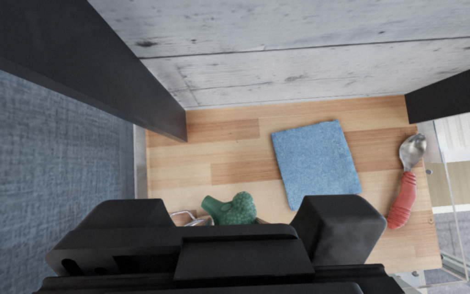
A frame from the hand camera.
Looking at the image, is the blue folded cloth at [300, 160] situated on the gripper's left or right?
The side of the gripper that the blue folded cloth is on is the right.

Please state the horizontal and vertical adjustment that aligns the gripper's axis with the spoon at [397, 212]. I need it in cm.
To line the gripper up with the spoon at [397, 212] in its own frame, it should move 21.6 centimeters right and 3.8 centimeters down.

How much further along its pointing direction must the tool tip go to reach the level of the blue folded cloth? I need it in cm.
Projected onto the approach axis, the distance from the fingertips to the blue folded cloth comes to 8.1 centimeters.

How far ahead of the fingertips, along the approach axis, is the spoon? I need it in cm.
For the fingertips to be even with the spoon, the arm must advance 3.6 centimeters.

